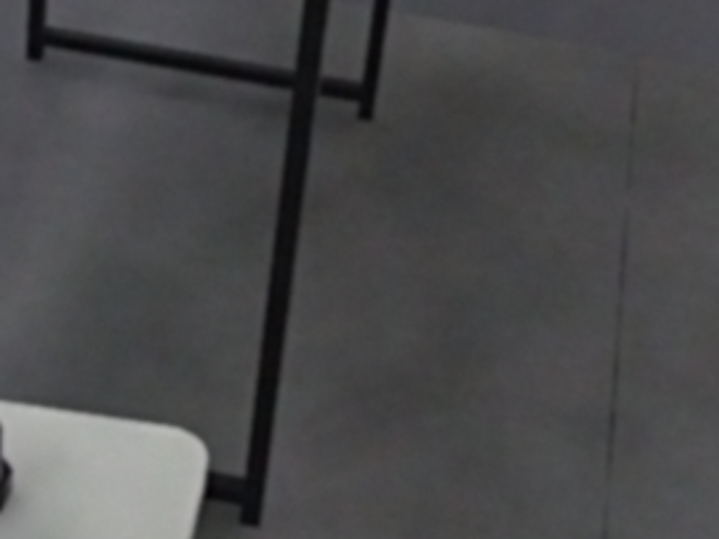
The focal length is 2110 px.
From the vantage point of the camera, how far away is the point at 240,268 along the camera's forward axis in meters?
3.417

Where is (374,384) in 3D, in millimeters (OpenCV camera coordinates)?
(23, 174, 3206)

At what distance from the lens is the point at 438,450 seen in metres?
3.093

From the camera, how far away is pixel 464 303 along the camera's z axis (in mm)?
3414

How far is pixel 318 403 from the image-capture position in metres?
3.149

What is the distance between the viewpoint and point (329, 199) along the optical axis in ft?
11.884

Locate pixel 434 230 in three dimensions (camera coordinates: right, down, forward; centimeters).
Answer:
(12.6, -6.6, 358.3)

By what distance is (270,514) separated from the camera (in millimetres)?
2928

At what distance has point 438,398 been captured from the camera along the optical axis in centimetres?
319.7

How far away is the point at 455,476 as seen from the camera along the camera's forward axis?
304.8 centimetres

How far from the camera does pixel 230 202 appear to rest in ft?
11.734
